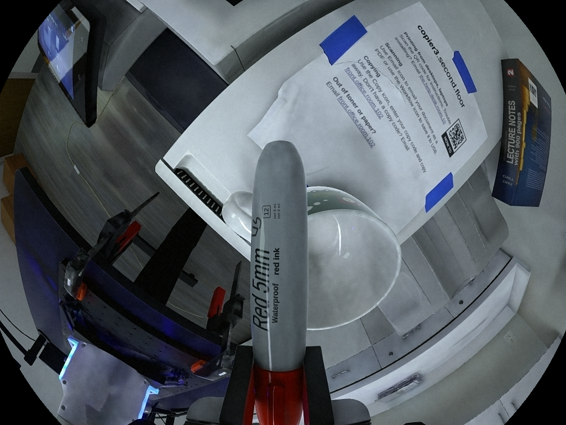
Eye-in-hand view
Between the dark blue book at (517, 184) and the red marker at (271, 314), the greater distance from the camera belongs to the dark blue book.
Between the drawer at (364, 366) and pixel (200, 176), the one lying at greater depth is the drawer at (364, 366).
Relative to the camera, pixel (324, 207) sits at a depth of 13 cm.
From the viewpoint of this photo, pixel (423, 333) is 78 cm away.
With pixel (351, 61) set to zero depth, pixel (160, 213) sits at 108 cm.
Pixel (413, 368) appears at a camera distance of 78 cm.
